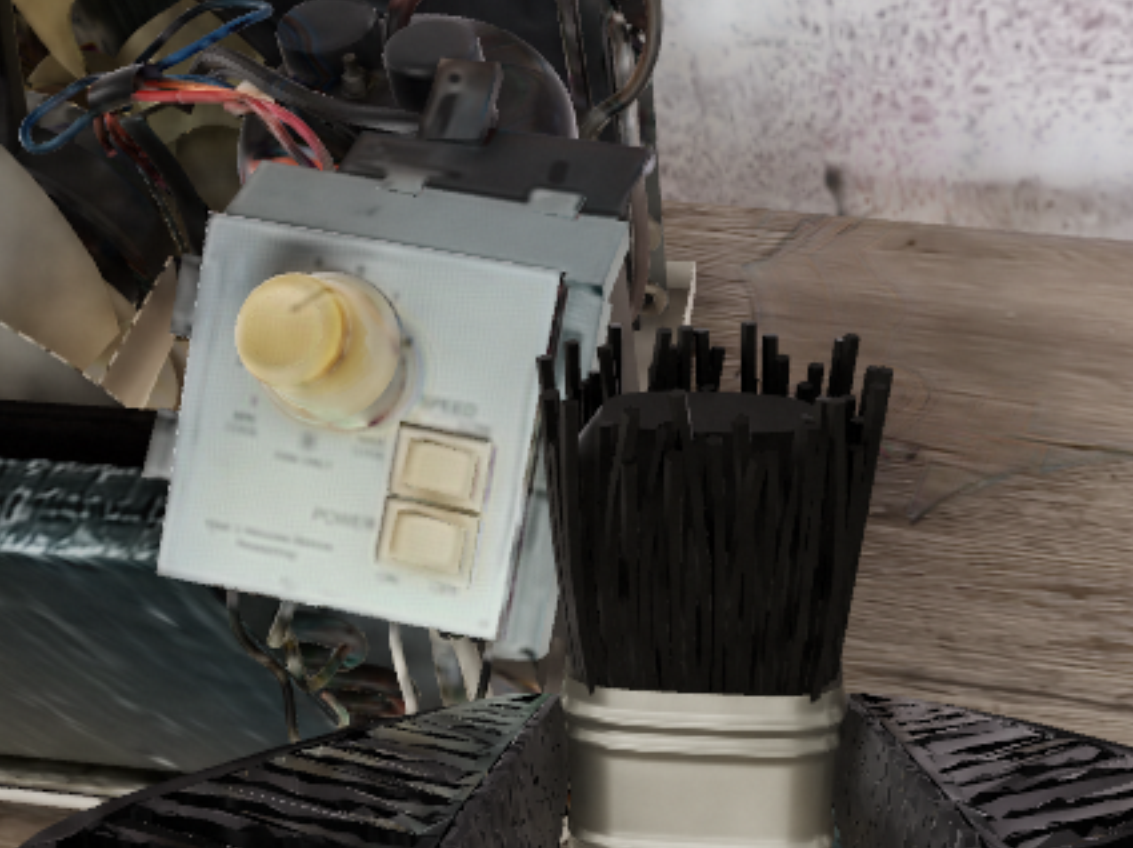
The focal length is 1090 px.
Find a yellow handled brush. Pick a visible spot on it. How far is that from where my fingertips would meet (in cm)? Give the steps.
Where the fingertips would meet: pixel (698, 735), depth: about 11.4 cm
Yellow handled brush: pixel (694, 518), depth: about 8.7 cm
Ahead = object depth - fingertip depth = 8.7 - 11.4 = -2.7 cm
Right of the fingertips: about -0.1 cm
Down from the fingertips: about -2.5 cm
Straight-line distance = sqrt(ahead^2 + right^2 + down^2) = sqrt((-2.7)^2 + (-0.1)^2 + (-2.5)^2) = 3.7 cm
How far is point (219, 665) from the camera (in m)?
0.323
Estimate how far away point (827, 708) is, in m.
0.100
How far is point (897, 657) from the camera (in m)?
0.497
